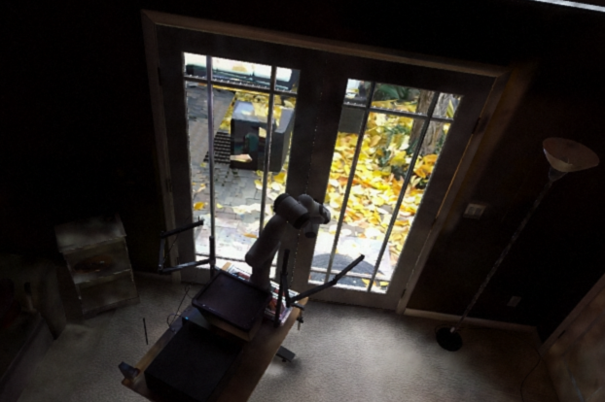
**Question:** What is the Euclidean distance between the side table seen at <101, 289> and the black rectangular box seen at <202, 360>? Roughly is fine.
**Answer:** 5 feet

**Question:** Which one is deeper in the image, the floor lamp seen at <581, 157> or the side table seen at <101, 289>?
**Answer:** I think the side table.

**Question:** Exceeds 0.96 feet in width: the black rectangular box seen at <202, 360>? Yes or no?
**Answer:** yes

